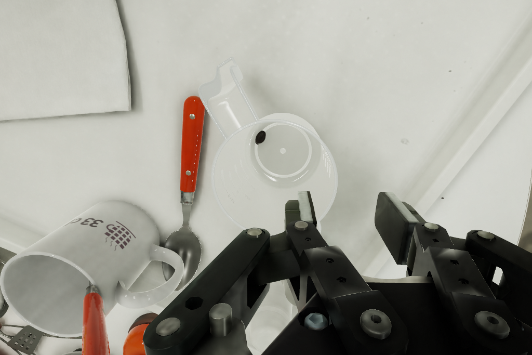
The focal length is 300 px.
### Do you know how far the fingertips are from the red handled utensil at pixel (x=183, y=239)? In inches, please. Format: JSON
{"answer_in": 8.0}

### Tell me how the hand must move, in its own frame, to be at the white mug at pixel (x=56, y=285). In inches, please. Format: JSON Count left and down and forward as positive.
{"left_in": 9.3, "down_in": 4.3, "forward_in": 2.8}

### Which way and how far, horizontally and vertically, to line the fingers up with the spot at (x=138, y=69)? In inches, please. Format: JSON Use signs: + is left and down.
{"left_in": 6.1, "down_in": -2.8}

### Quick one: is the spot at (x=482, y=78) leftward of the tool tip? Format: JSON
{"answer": false}

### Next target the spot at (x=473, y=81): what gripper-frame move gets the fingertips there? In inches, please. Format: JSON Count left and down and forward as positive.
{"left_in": -4.7, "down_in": -2.4, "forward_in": 4.1}

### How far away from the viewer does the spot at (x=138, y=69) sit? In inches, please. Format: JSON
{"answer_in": 10.2}

